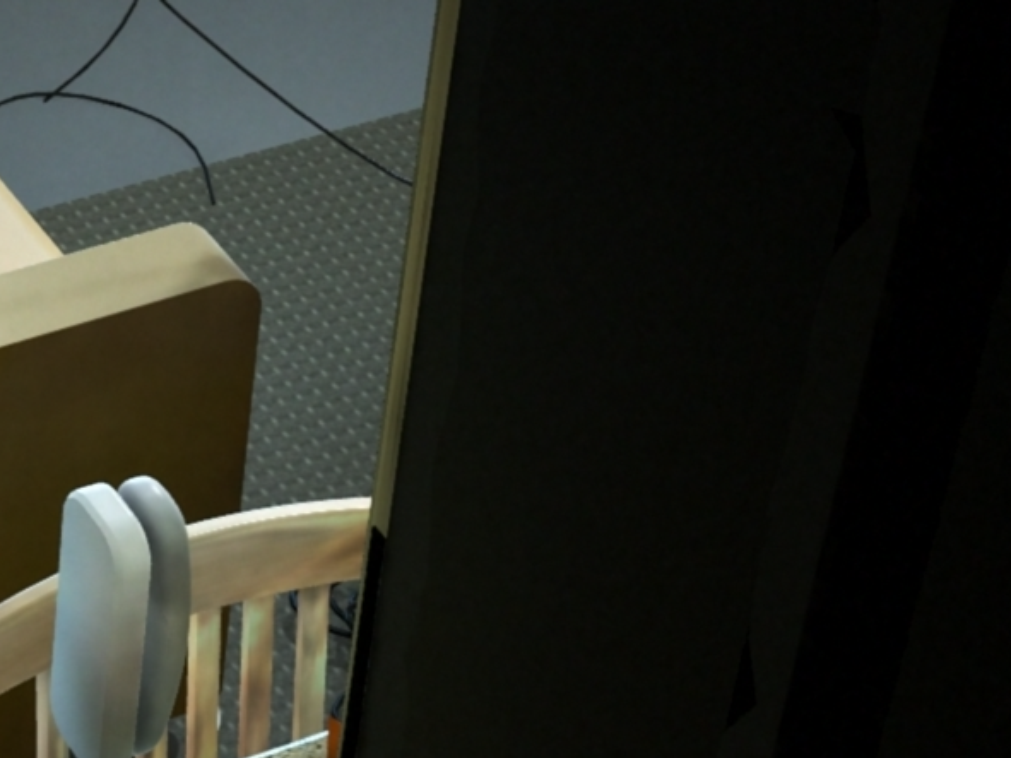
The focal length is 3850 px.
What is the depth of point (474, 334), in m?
1.83
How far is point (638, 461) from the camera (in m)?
1.72
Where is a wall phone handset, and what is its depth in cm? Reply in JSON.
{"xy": [124, 635], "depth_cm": 234.6}
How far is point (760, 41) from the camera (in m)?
1.55
